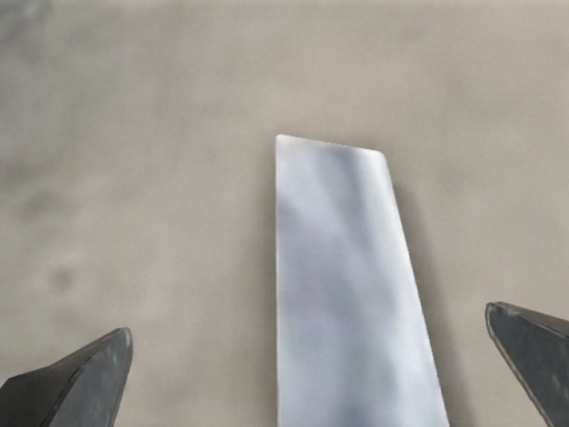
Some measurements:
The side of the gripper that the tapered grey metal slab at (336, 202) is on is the right.
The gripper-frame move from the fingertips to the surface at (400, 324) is 4.0 centimeters right, 3.1 centimeters down and 6.6 centimeters forward.
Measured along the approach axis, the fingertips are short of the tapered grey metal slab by 9.7 centimeters.
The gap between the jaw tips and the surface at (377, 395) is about 7.8 centimeters.
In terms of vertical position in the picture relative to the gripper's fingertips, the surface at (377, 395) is further down.
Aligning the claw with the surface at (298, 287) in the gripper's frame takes 0.5 centimeters right and 2.1 centimeters down.
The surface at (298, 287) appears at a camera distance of 21.4 centimeters.
